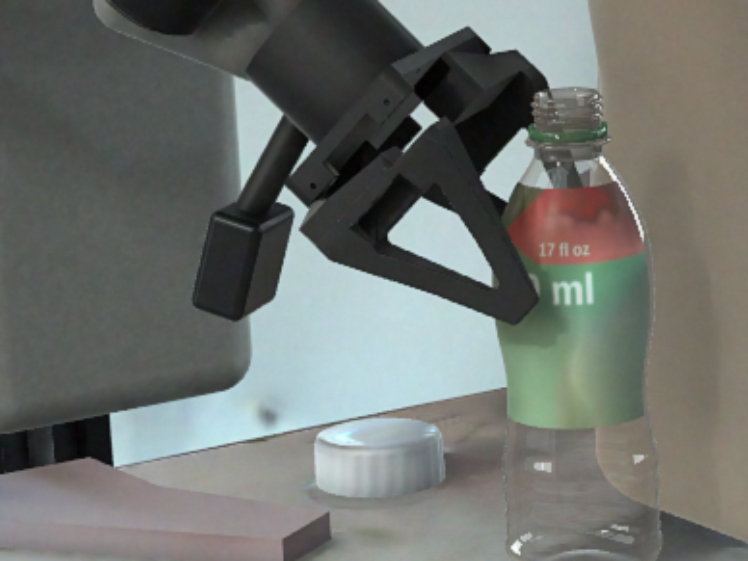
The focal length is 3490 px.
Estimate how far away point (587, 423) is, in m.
1.337
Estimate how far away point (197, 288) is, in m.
1.387
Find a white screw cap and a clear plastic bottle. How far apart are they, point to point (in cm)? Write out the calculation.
White screw cap: pixel (382, 459), depth ≈ 149.4 cm
Clear plastic bottle: pixel (602, 490), depth ≈ 134.3 cm
Offset in the image plane ≈ 8.0 cm
Depth offset = 149.4 - 134.3 = 15.1 cm
Distance = √(offset in the image plane² + depth offset²) = √(8.0² + 15.1²) = 17.1 cm
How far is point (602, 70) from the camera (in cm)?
141.7
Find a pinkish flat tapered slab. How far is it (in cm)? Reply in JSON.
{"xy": [33, 502], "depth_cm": 147.8}
